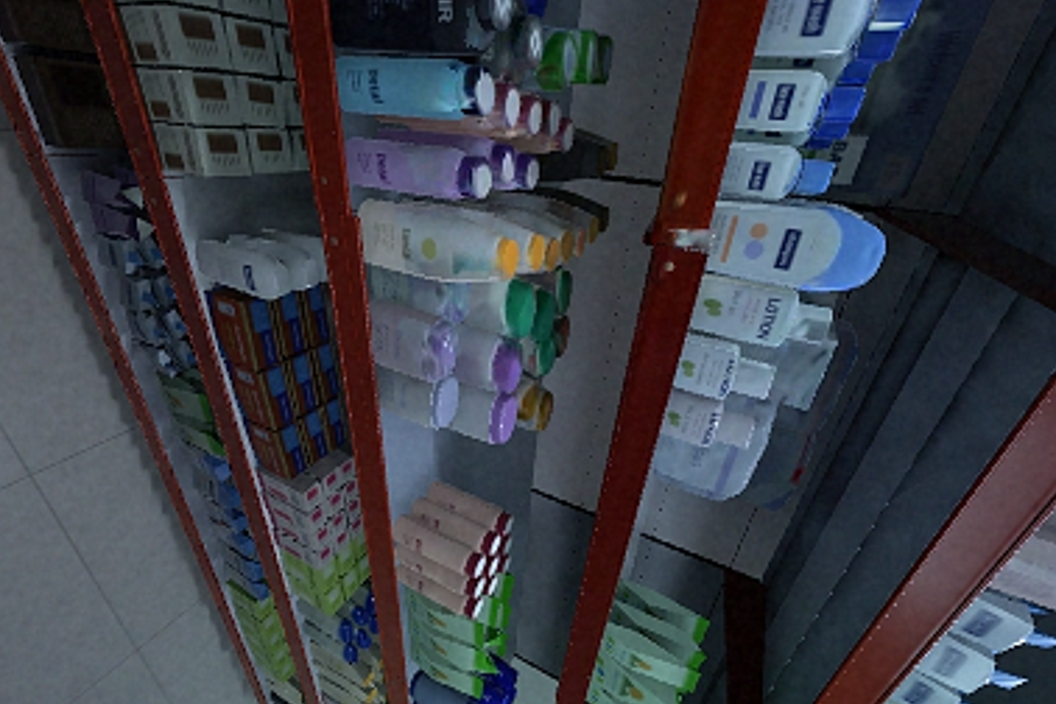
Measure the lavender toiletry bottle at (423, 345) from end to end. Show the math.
True size ≈ 10.0 cm
Endpoints: (372, 328), (454, 356)
Apparent size = √((454 − 372)² + (356 − 328)²) = 87 px
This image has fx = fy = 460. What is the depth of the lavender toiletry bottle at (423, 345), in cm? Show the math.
Depth = focal length × true size ÷ apparent size = 460 × 10.0 ÷ 87 = 52.9 cm
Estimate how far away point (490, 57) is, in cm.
40.4
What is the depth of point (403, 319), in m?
0.509
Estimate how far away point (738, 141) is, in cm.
40.9
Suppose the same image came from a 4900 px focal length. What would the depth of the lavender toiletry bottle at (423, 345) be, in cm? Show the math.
Depth = focal length × true size ÷ apparent size = 4900 × 10.0 ÷ 87 = 563.2 cm
